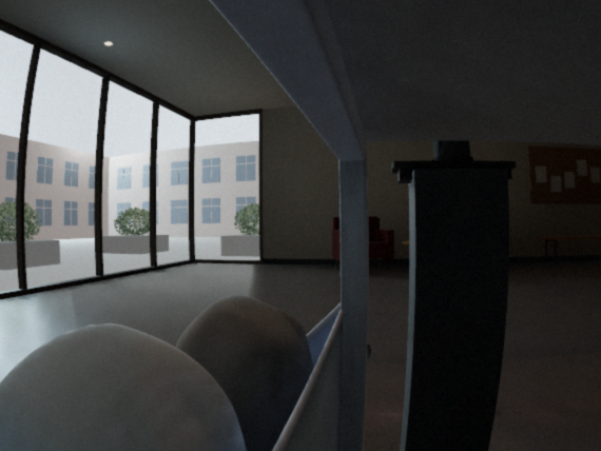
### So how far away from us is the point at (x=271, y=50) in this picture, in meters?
0.091 meters

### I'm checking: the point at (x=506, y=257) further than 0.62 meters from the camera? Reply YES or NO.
NO

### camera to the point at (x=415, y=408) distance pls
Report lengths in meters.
0.519 meters

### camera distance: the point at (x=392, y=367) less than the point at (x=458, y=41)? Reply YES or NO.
NO

